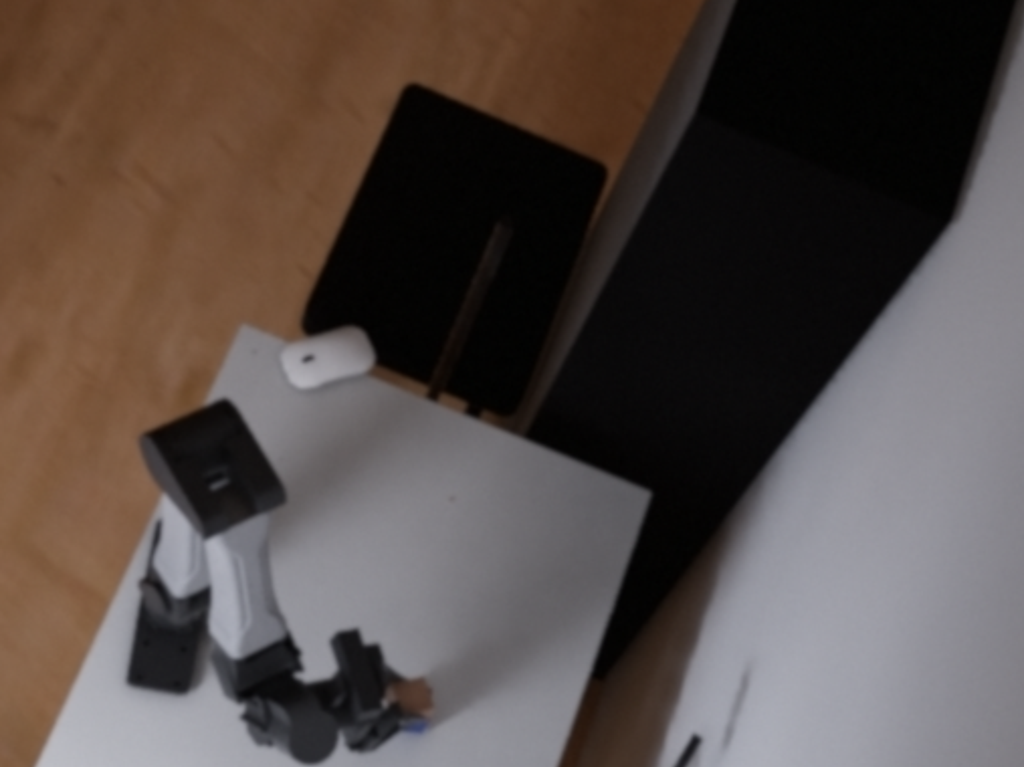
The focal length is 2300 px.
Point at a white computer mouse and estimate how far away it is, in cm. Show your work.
Location: (308, 364)
Endpoints: (286, 369), (369, 345)
Size in pixels = sqrt((369 - 286)^2 + (369 - 345)^2) = 86 px
Actual size ≈ 10.2 cm
Distance from the camera = focal length * actual size / size in pixels = 2300 * 10.2 / 86 = 272.8 cm
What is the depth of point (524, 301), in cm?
306.0
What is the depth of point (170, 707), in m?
2.478
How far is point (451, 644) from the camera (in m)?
2.595
